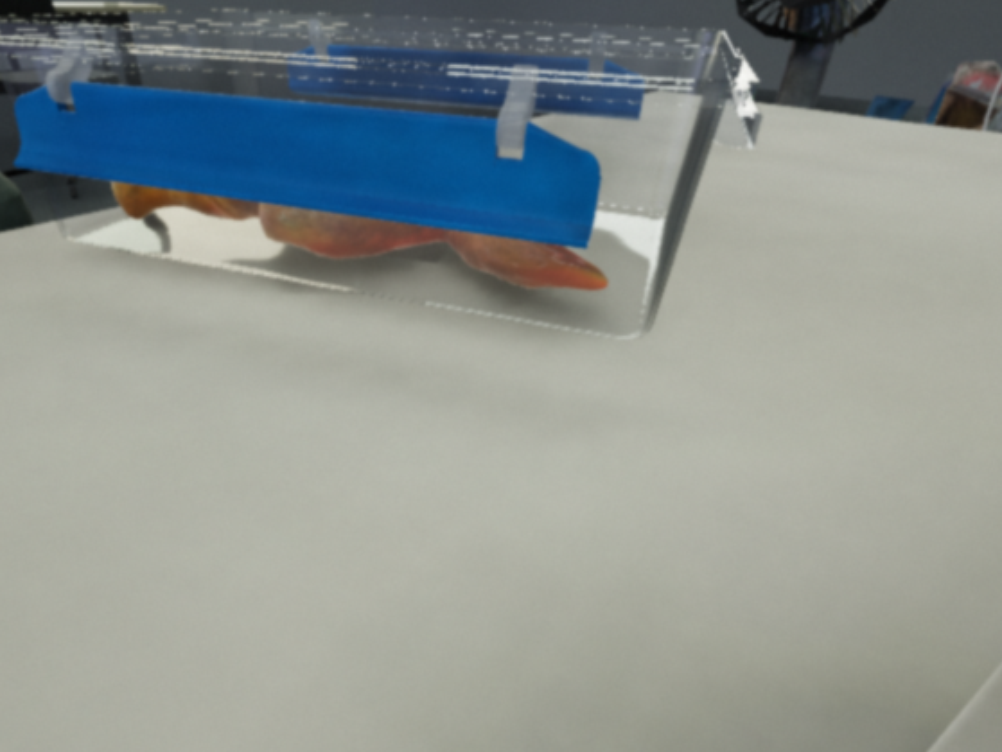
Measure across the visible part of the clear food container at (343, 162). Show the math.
True span ≈ 16.7 cm
Edge pixels: (18, 156), (698, 185)
Apparent span = √((698 - 18)² + (185 - 156)²) = 681 px
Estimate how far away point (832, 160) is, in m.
0.334
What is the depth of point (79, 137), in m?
0.160
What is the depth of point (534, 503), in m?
0.106
